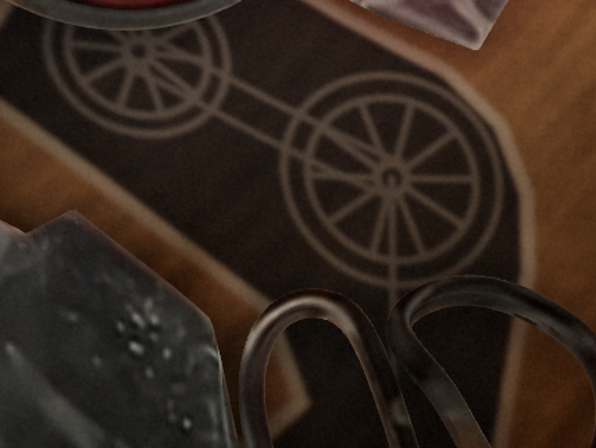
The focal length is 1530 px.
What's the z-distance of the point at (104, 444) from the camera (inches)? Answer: Maybe 11.7 inches.
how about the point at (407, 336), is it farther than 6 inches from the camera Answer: yes
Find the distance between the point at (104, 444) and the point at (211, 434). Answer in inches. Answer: It comes to 1.1 inches.
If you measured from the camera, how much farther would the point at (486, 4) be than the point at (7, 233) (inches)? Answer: 3.1 inches behind.
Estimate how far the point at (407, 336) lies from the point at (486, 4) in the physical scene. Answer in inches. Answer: They're about 3.7 inches apart.
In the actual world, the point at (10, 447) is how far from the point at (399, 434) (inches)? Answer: I'd say 3.2 inches.
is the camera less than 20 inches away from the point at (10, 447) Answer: yes
